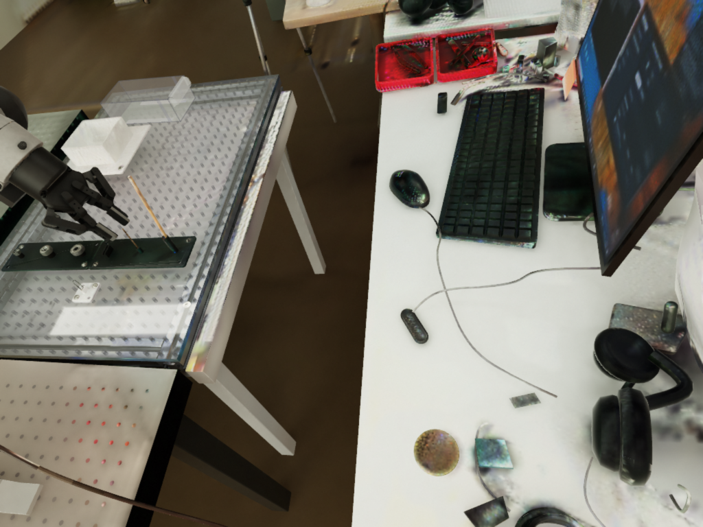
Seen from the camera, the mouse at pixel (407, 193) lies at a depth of 86.3 centimeters.
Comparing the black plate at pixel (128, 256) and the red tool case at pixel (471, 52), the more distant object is the red tool case.
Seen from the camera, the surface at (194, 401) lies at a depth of 148.5 centimeters.
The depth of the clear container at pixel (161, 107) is 107.4 centimeters.
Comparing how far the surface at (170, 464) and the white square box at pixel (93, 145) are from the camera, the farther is the surface at (170, 464).
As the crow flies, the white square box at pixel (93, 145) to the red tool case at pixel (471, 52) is 94.1 centimeters.
